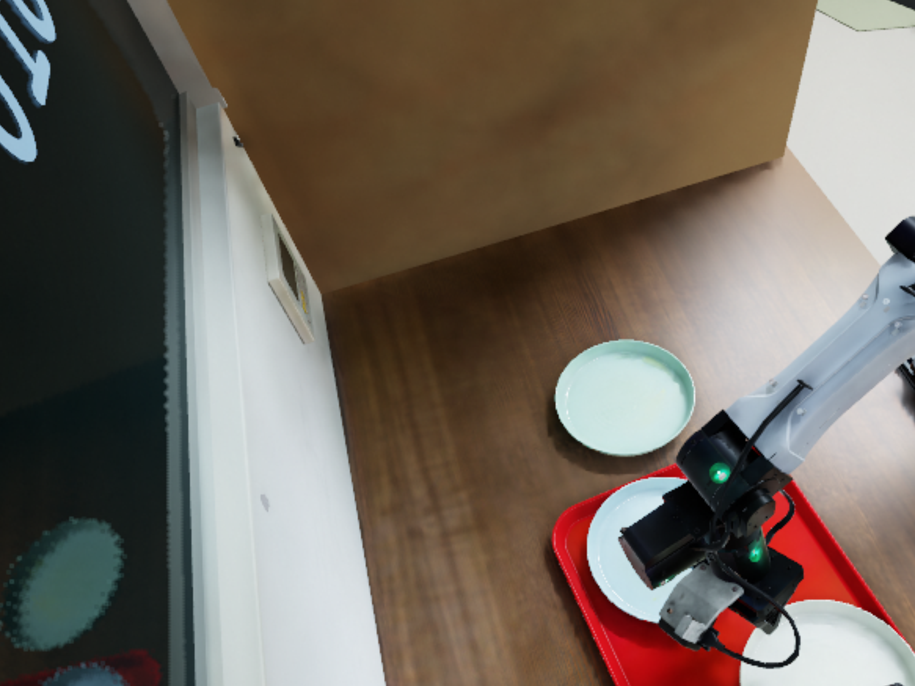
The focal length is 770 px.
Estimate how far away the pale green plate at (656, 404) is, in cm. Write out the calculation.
Physical size ≈ 18.5 cm
Edge pixels: (555, 398), (695, 398)
Size in the image = 695 - 555 = 140 px
Distance from the camera = focal length * physical size / size in the image = 770 * 18.5 / 140 = 101.8 cm
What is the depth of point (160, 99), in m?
0.840
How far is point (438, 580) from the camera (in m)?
0.952
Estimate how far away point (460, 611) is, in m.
0.926
